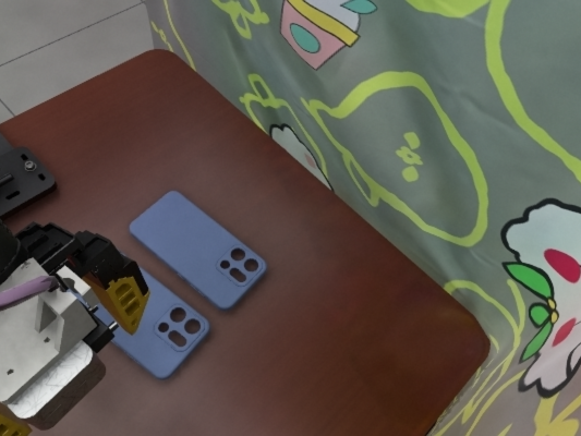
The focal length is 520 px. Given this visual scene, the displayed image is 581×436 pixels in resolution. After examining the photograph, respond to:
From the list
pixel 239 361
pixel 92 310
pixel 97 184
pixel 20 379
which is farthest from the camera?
pixel 97 184

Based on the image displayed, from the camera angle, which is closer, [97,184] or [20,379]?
[20,379]

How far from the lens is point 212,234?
0.58m

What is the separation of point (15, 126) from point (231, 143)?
0.26m

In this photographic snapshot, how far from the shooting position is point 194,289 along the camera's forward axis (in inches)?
21.95

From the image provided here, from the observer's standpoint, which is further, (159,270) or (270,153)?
(270,153)

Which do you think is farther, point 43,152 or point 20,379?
point 43,152

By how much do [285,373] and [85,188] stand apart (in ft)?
1.02

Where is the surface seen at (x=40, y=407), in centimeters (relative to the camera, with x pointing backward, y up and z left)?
(-24.2, -8.7, 11.5)

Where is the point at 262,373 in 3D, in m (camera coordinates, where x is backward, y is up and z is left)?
(-0.520, -0.156, 0.028)

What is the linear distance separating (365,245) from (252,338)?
0.17 metres

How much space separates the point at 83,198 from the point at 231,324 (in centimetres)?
22.7

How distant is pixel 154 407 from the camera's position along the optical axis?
49.4cm

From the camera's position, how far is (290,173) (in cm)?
64.8

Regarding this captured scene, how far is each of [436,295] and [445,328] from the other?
0.04m

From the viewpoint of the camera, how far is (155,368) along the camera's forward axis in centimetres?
50.1

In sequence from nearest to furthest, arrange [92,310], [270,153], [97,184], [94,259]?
1. [92,310]
2. [94,259]
3. [97,184]
4. [270,153]

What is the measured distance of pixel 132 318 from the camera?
364mm

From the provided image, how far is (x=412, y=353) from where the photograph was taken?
0.55m

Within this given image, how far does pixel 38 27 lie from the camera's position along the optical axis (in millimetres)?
1743

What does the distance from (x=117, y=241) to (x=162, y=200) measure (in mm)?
68

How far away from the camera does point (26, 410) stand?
242 millimetres

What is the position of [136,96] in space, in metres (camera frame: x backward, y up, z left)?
(-0.683, 0.159, 0.201)
